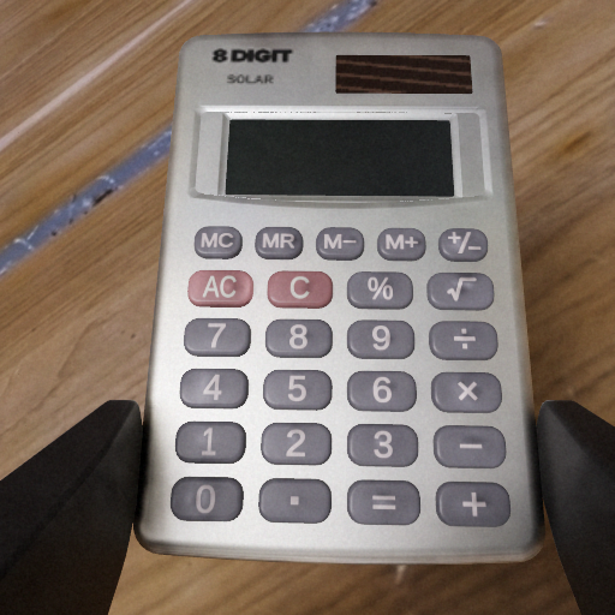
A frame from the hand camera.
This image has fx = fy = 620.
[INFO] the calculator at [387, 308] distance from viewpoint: 0.09 metres
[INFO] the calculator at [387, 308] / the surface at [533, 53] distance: 0.18 metres
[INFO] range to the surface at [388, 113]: 0.10 metres
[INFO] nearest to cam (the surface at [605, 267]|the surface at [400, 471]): the surface at [400, 471]
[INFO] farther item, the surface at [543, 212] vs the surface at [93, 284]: the surface at [93, 284]
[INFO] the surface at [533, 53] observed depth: 0.23 metres
